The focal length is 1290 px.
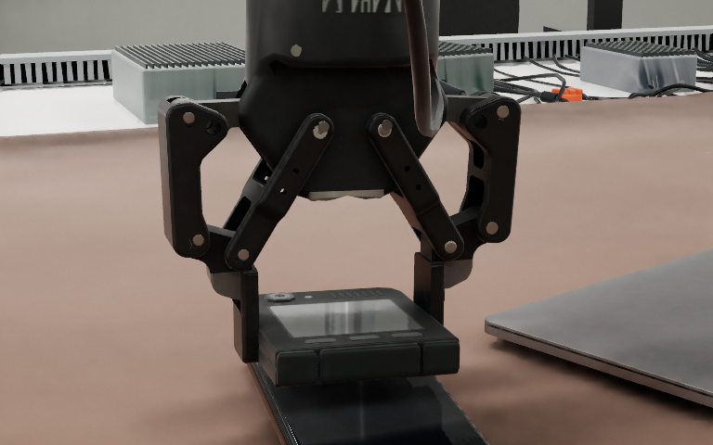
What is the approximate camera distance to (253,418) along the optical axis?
1.741 ft

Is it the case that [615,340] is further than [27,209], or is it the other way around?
[27,209]

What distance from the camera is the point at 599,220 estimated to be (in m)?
0.86

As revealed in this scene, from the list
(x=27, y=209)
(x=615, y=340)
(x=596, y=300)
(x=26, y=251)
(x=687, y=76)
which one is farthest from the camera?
(x=687, y=76)

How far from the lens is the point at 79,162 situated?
1068mm

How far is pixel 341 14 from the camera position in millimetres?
463

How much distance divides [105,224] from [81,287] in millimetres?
148

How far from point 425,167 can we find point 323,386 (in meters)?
0.54

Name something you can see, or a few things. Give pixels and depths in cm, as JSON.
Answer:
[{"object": "silver laptop", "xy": [580, 327], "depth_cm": 59.6}, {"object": "small black gadget", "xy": [314, 350], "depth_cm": 47.8}]

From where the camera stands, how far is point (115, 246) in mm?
803

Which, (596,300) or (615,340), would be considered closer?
(615,340)

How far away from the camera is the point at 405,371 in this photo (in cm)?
48.7

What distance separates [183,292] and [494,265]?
0.18 metres

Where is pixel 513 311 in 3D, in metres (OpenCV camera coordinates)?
(0.076, 0.043, 0.623)

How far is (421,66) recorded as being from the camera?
0.34 metres

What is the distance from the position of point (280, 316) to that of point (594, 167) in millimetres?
574

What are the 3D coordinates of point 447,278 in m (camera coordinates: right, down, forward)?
(0.037, 0.023, 0.525)

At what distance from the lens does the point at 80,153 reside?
43.66 inches
